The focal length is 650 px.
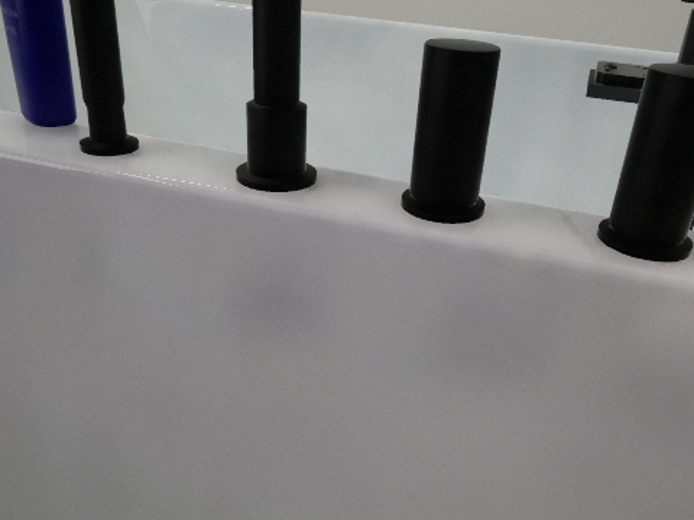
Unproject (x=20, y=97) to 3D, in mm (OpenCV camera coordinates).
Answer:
(-214, -107, 436)

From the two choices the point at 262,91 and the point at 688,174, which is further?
the point at 262,91

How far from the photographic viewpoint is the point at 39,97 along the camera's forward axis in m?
0.423

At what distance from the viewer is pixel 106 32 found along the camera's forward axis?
0.366m

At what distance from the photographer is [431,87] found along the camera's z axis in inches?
12.11

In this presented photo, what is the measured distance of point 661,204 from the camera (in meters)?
0.293

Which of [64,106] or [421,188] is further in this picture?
[64,106]

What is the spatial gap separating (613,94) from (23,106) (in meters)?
0.479

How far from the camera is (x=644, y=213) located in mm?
298

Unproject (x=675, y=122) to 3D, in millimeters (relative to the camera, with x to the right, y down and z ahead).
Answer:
(143, -60, 277)

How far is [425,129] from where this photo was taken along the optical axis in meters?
0.318

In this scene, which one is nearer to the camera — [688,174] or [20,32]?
[688,174]

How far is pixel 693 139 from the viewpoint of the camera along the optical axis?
27.8 cm

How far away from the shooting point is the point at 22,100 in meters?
0.436

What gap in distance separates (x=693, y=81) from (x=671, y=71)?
0.043 ft

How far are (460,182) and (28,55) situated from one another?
28.3 centimetres

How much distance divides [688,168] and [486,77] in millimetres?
100
